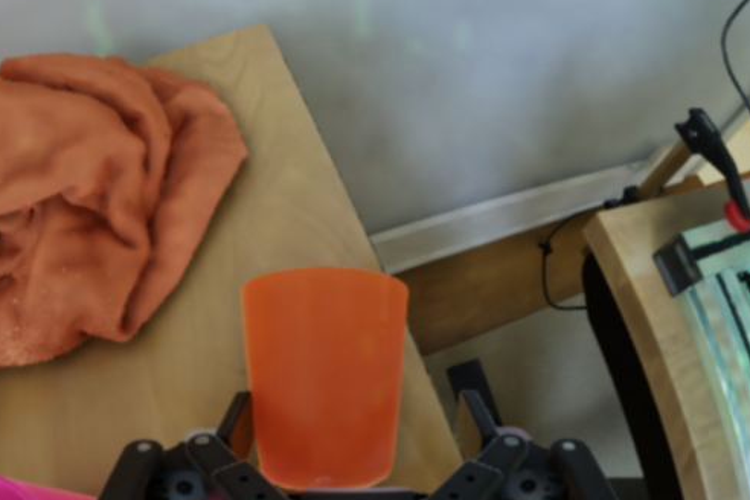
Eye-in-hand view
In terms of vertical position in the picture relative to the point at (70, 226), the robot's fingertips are further down.
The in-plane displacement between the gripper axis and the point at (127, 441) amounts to 12.6 cm left and 3.8 cm down.
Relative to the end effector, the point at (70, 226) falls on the left.
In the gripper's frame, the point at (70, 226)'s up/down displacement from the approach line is 7.7 cm up.
